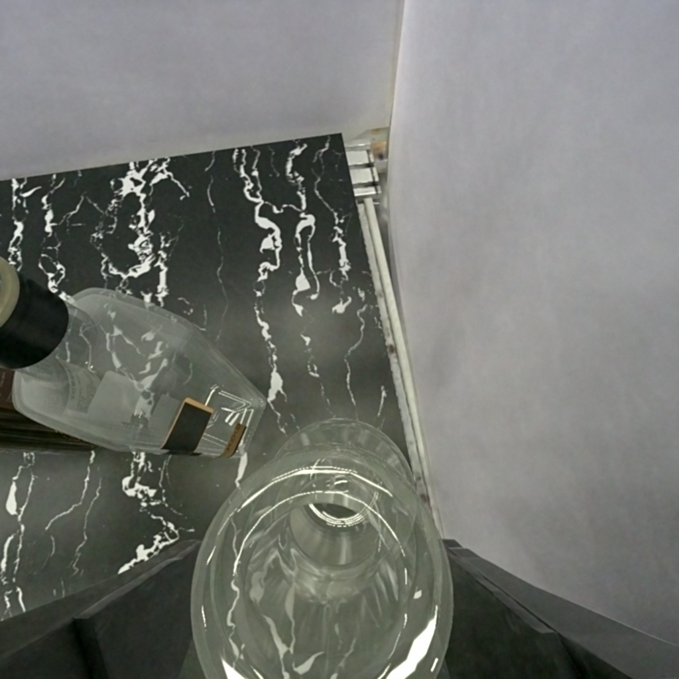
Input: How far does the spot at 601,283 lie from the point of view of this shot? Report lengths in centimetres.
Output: Somewhere near 8.1 centimetres.
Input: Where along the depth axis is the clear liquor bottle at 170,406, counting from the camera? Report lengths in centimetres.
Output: Around 17.3 centimetres.
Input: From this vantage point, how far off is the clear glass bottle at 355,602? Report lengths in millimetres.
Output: The camera is 59 millimetres from the clear glass bottle at 355,602.
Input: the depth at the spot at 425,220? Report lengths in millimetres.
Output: Looks like 252 millimetres.
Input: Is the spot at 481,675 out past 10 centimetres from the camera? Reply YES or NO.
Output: NO.
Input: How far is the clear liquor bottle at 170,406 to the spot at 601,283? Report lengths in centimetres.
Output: Estimated: 16.9 centimetres.
